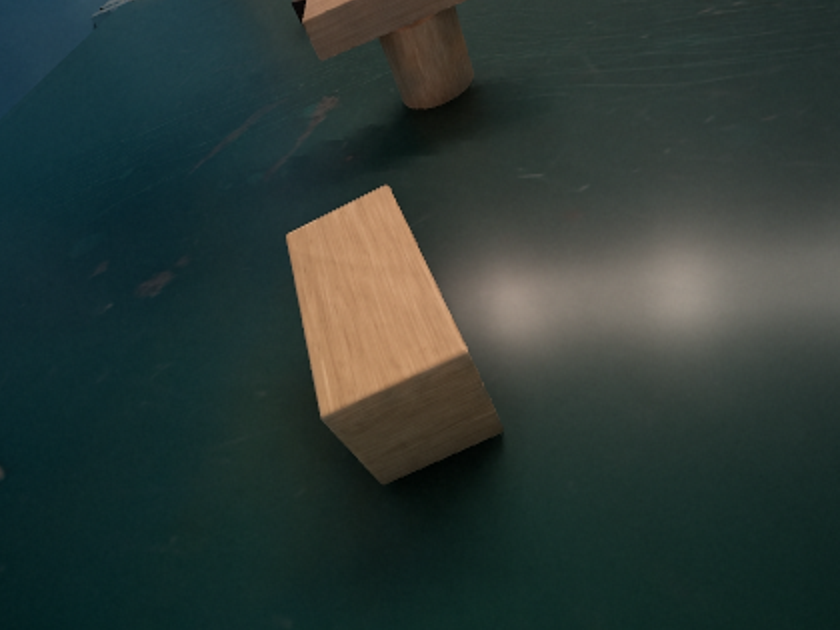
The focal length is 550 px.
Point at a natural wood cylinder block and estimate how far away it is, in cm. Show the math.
Pixel: (421, 45)
Edges: (416, 22), (447, 101)
Span in pixels = sqrt((447 - 416)^2 + (101 - 22)^2) = 85 px
Real span: about 3.0 cm
Depth = focal length * real span / span in pixels = 550 * 3.0 / 85 = 19.4 cm
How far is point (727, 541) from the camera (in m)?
0.089
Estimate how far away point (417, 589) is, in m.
0.102
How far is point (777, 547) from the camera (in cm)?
8.6
